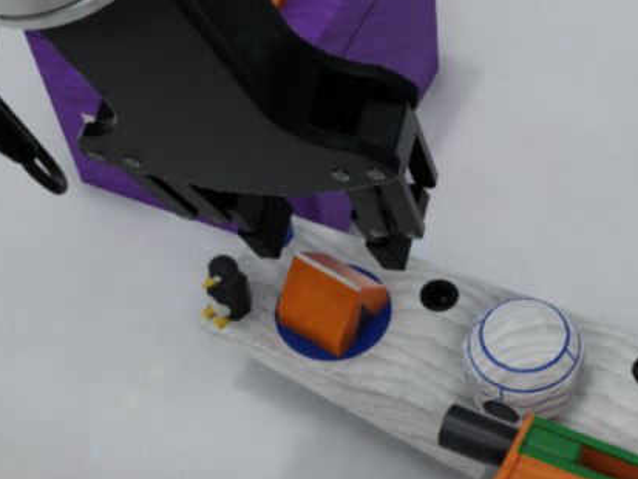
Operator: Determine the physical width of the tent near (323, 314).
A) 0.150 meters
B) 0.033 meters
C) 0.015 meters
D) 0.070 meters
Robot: B)
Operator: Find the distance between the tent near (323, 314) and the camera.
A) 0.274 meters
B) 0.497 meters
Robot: B)
